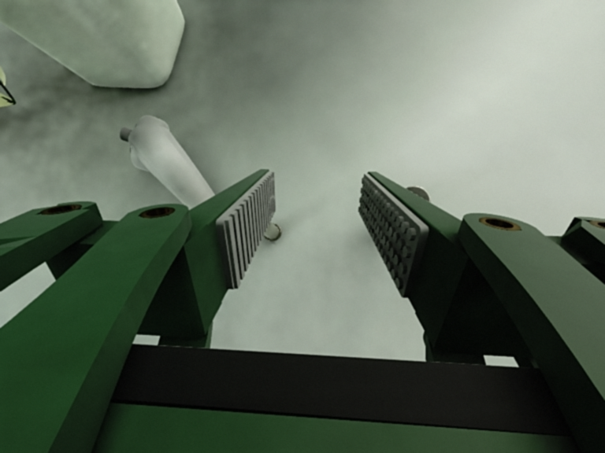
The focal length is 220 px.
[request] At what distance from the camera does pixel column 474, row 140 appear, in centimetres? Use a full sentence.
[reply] The z-distance from the camera to pixel column 474, row 140 is 21.6cm.
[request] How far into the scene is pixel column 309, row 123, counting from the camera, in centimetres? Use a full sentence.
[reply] Seen from the camera, pixel column 309, row 123 lies at a depth of 24.0cm.
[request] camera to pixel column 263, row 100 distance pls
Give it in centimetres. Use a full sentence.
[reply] The distance from the camera to pixel column 263, row 100 is 25.2cm.
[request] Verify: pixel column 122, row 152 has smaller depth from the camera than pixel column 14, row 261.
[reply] No.
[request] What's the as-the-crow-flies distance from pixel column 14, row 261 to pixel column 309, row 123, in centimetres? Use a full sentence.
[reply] The 3D distance between pixel column 14, row 261 and pixel column 309, row 123 comes to 24.5cm.
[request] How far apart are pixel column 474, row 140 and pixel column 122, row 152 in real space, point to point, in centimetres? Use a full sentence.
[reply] The distance from pixel column 474, row 140 to pixel column 122, row 152 is 38.5cm.
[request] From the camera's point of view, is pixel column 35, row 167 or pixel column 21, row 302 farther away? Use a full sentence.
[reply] For pixel column 21, row 302 versus pixel column 35, row 167, the deeper object is pixel column 35, row 167.
